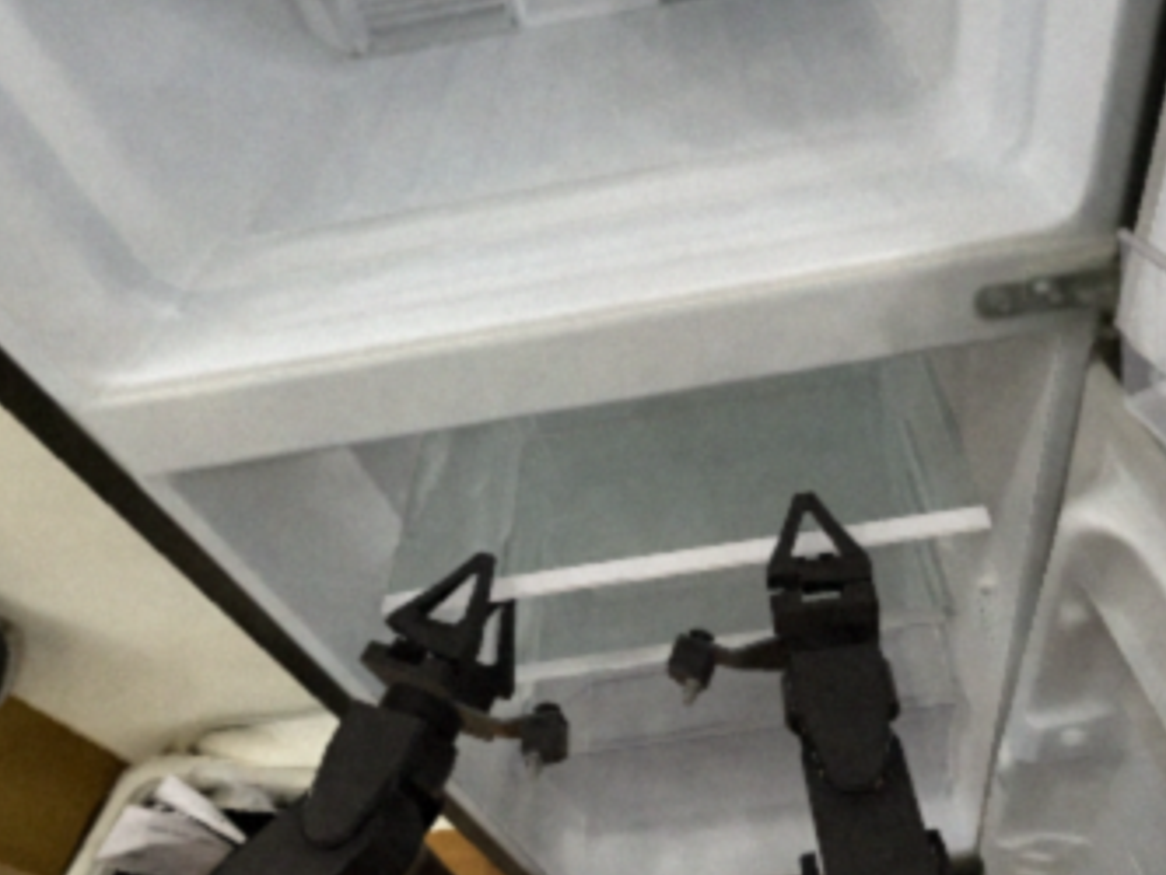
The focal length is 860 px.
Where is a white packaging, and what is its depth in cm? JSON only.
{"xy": [180, 862], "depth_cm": 78.4}
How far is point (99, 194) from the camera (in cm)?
40.3
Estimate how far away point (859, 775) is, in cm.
46.6
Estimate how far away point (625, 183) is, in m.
0.448
